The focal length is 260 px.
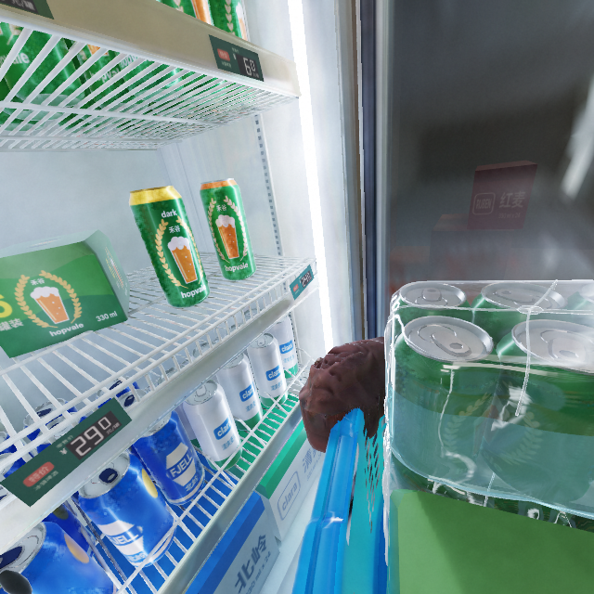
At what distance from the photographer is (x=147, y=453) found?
359 mm

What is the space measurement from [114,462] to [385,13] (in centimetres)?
67.6

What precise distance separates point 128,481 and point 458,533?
0.348m

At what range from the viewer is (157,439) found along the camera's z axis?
0.358 meters

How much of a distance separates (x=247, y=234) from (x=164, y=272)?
15.3cm

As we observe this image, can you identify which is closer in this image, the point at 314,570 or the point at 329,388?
the point at 314,570

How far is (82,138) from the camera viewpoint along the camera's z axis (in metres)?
0.438

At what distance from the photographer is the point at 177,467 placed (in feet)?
1.274

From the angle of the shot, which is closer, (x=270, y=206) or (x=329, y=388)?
(x=329, y=388)

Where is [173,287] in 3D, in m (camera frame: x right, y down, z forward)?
(-0.177, -0.014, 0.364)

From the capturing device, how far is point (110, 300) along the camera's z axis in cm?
35.5

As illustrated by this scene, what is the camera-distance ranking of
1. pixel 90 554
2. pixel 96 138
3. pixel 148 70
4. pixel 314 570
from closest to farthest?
pixel 314 570
pixel 148 70
pixel 90 554
pixel 96 138

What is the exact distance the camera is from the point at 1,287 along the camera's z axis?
0.296 metres

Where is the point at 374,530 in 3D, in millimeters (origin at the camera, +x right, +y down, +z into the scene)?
(102, 307, 336)

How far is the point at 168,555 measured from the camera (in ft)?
1.200

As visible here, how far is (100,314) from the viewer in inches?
13.93

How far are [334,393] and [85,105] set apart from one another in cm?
50.2
